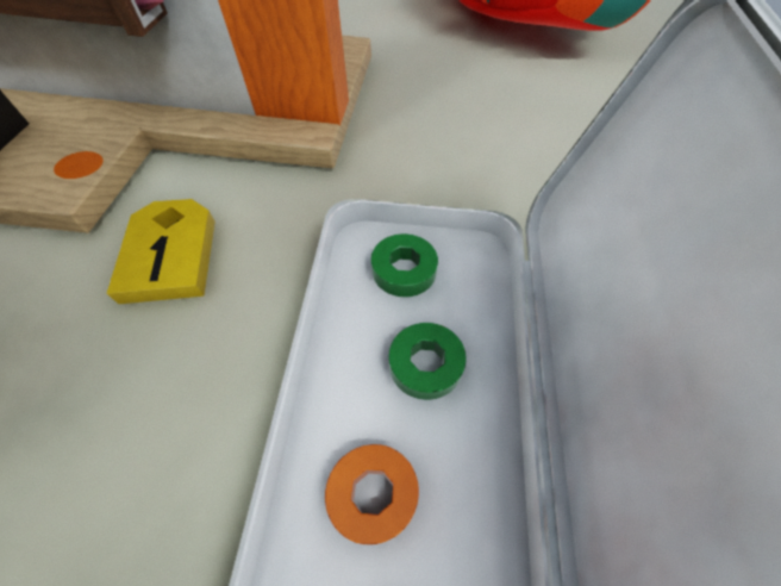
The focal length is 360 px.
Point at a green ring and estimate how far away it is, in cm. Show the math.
Position in the image: (417, 336)
Endpoints: (389, 361), (466, 361)
Apparent span = 466 − 389 = 77 px
True span ≈ 2.9 cm
Depth = focal length × true span ÷ apparent span = 360 × 2.9 ÷ 77 = 13.6 cm
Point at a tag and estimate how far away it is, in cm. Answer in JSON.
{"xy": [167, 254], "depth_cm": 16.6}
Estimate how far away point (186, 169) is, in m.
0.208
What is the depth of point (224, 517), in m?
0.123
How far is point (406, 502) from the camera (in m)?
0.116
